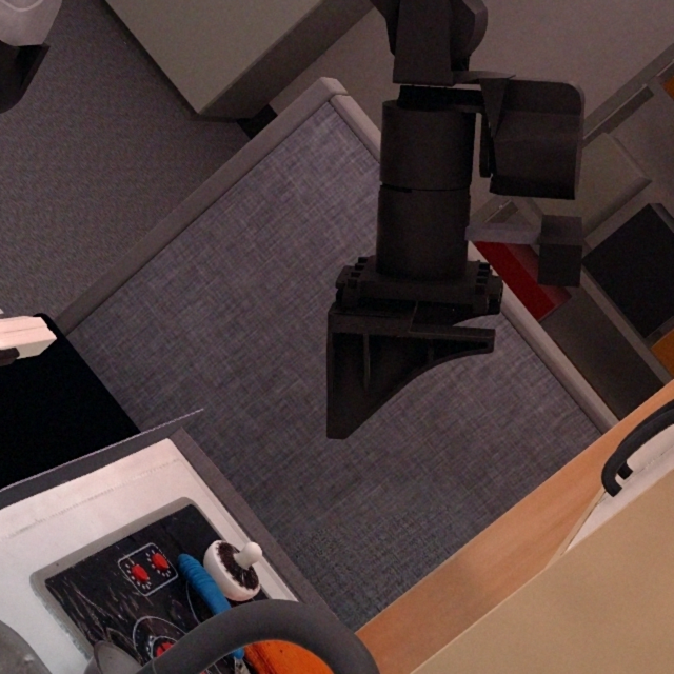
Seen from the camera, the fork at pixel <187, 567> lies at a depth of 124.5cm.
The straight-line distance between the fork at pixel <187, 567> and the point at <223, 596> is 3.1cm.
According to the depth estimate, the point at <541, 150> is 109.3cm from the camera.
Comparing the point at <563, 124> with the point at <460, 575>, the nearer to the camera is the point at <563, 124>.
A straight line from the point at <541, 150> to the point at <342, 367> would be 17.8cm long.
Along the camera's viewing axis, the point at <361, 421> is 114.3cm out.
